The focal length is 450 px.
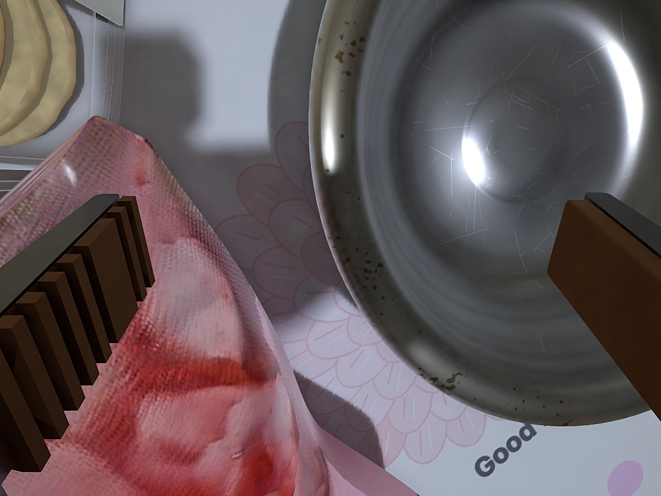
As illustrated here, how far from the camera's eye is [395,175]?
0.169 meters

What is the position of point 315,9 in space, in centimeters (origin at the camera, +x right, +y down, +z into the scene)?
(-0.5, -8.3, 15.7)

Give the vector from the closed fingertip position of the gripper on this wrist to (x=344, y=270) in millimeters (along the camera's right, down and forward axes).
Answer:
(0, 8, 44)

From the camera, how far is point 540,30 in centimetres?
17.4

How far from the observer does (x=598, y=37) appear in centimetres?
17.9

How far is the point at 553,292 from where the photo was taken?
185mm

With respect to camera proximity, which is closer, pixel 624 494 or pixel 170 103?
pixel 170 103

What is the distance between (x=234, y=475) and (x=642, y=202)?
0.623 ft

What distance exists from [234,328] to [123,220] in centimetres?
3.9

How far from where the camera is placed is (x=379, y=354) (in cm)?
18.5

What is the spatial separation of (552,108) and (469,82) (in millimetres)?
37

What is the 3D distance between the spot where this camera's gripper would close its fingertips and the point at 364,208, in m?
0.045

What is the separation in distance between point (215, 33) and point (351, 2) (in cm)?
6.3

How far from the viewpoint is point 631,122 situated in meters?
0.188

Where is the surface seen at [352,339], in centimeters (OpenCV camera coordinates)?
(0.9, 3.7, 18.1)

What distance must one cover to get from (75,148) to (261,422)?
0.216ft

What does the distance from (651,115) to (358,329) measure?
5.86 inches

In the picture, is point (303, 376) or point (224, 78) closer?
point (224, 78)

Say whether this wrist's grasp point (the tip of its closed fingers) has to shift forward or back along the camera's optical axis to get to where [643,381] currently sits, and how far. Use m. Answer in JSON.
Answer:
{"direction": "back", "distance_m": 0.021}

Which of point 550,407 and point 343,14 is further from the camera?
point 550,407

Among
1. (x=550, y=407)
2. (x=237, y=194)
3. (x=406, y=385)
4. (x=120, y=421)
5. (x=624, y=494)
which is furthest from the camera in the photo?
(x=624, y=494)

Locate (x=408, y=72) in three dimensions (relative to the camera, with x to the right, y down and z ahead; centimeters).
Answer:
(2.8, -6.3, 16.3)

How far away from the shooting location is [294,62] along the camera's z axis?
0.159m

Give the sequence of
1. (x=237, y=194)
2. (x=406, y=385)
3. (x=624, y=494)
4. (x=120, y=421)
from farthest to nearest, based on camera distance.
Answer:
(x=624, y=494), (x=406, y=385), (x=237, y=194), (x=120, y=421)

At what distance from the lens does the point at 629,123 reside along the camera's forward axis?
0.617 feet

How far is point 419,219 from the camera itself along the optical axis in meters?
0.175

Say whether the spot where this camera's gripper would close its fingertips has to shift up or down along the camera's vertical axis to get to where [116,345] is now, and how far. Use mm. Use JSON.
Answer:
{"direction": "down", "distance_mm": 20}
